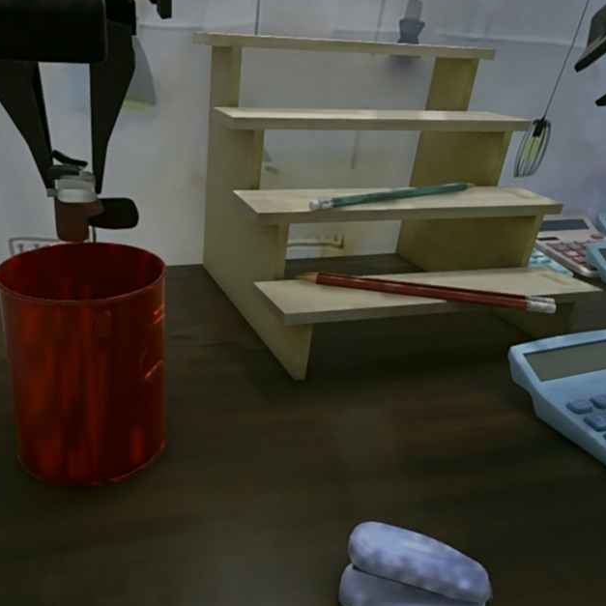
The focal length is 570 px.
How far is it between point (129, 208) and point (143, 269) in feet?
0.220

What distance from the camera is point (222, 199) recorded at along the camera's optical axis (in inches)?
23.70

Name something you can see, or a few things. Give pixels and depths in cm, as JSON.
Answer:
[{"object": "blue calculator", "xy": [602, 380], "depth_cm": 47.5}, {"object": "lilac mini stapler", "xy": [422, 574], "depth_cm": 25.2}, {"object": "red pencil", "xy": [381, 287], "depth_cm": 48.3}, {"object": "light wooden tiered shelf", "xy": [500, 234], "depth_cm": 62.3}, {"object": "red bucket", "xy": [102, 309], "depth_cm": 29.1}]

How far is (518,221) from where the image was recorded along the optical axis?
60.1cm

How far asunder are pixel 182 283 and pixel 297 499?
351 millimetres

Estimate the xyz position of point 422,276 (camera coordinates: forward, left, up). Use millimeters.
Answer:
(537, -105, 21)

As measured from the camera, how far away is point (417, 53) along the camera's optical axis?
2.055ft

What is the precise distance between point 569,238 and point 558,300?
0.368 meters

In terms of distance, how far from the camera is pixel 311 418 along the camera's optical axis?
1.377 ft

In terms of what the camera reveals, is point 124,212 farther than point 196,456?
No

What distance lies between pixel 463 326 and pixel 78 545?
0.430 m

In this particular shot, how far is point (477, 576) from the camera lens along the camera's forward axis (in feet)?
0.855

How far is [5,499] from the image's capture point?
12.19 inches

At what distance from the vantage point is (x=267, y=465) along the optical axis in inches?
14.39

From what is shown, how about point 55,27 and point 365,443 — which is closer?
point 55,27

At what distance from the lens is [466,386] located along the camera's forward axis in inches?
19.17

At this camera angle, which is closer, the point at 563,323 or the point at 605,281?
the point at 563,323

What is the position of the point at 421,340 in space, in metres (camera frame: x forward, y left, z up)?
(0.557, -0.110, -0.038)
